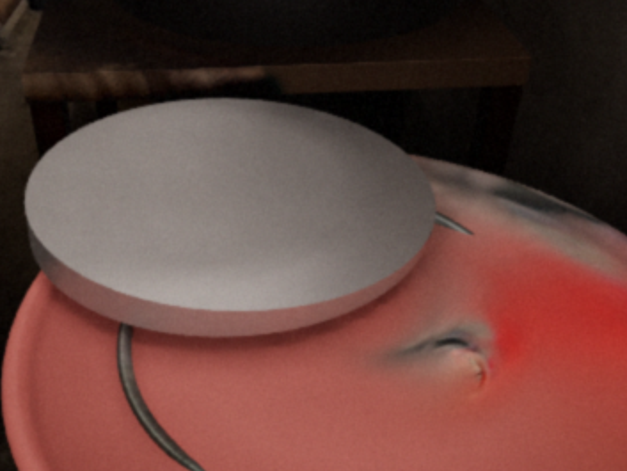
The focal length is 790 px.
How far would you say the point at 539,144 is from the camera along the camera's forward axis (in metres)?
1.383

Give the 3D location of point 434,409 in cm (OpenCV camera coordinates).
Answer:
(5.2, 7.5, 34.7)

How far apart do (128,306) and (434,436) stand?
0.487ft

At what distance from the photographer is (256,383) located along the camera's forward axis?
0.358m

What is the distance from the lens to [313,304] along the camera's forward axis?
1.205 feet

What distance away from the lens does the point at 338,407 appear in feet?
1.138

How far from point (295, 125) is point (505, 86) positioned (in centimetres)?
34.5

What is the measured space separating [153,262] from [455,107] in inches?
58.03

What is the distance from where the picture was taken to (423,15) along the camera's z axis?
2.609 ft

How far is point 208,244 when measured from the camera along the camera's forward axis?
391 millimetres

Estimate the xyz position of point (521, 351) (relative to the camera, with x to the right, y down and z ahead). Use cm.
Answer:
(9.7, 5.4, 37.8)

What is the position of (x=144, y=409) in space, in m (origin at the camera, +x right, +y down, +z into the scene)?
(-0.073, 0.076, 0.340)

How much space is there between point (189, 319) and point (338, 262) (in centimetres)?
7.8

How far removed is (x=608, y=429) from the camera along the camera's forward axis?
33.9cm

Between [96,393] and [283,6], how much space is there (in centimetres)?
47.8

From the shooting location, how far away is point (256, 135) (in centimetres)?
48.6

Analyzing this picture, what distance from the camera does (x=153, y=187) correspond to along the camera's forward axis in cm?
43.4
